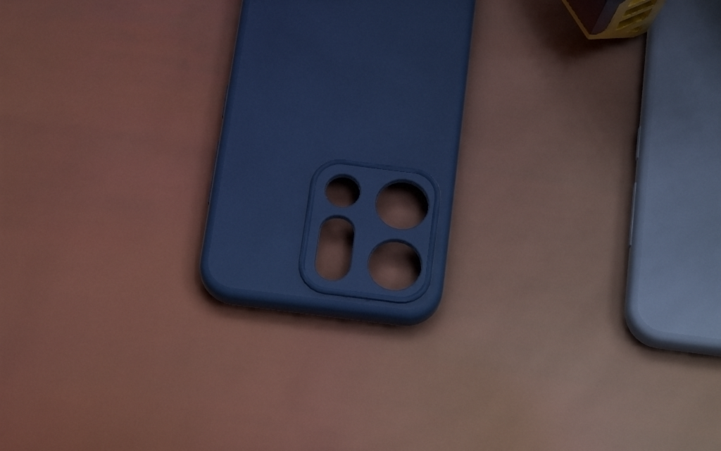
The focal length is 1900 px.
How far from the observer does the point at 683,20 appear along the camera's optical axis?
600 millimetres

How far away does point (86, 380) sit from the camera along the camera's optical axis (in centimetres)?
56.5

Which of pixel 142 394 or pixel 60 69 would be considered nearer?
pixel 142 394

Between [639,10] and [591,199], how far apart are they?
2.37 inches

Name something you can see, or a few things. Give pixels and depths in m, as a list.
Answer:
- dark blue phone case (359, 102): 0.587 m

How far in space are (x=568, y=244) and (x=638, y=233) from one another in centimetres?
2.2

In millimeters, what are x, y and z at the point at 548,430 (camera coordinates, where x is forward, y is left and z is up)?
(563, -55, -61)

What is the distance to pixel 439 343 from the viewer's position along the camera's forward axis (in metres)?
0.57

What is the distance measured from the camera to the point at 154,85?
1.966 feet

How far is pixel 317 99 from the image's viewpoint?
1.927ft

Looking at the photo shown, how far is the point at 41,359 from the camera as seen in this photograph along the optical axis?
567 mm

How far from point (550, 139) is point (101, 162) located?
140 mm

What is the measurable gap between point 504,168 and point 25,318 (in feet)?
0.50

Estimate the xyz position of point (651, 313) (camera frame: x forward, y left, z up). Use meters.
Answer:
(0.565, -0.086, -0.026)

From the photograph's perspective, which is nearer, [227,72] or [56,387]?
[56,387]

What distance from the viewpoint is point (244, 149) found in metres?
0.58

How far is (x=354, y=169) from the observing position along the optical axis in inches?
22.76
